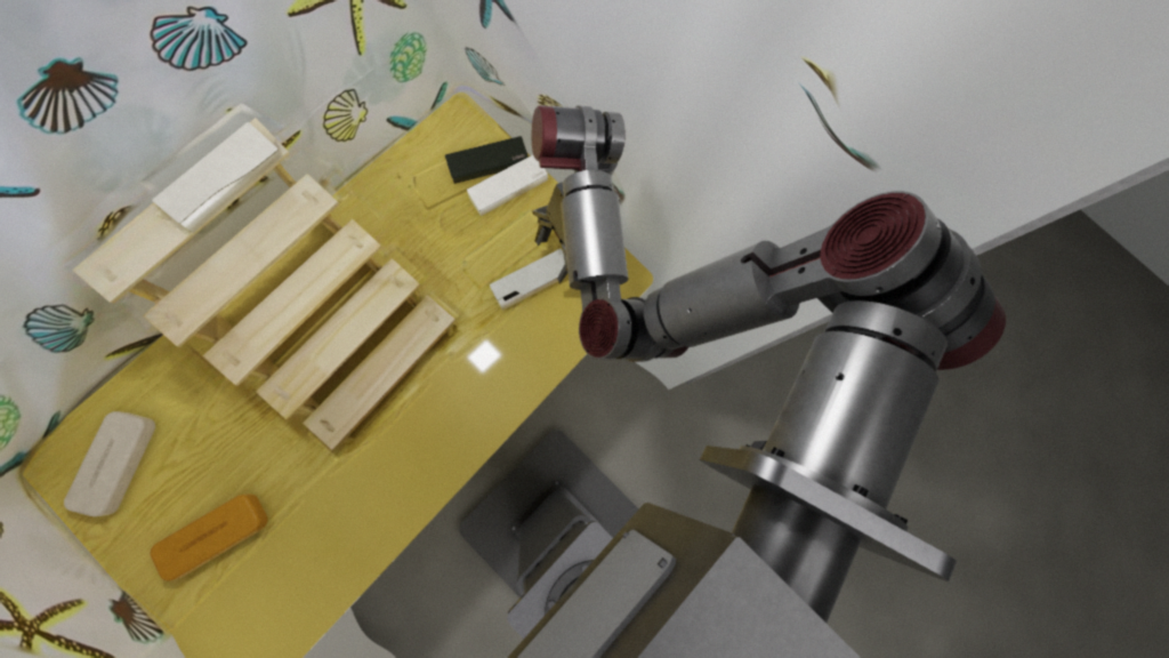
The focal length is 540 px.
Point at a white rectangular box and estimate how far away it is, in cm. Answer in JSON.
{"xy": [239, 165], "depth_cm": 73.8}
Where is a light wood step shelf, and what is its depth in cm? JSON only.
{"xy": [429, 321], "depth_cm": 98.3}
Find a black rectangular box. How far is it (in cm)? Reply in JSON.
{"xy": [485, 166], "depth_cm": 109.1}
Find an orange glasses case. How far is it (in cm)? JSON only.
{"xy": [228, 532], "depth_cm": 88.2}
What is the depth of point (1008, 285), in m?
2.038
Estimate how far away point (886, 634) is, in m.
1.705
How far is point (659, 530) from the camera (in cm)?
48.7
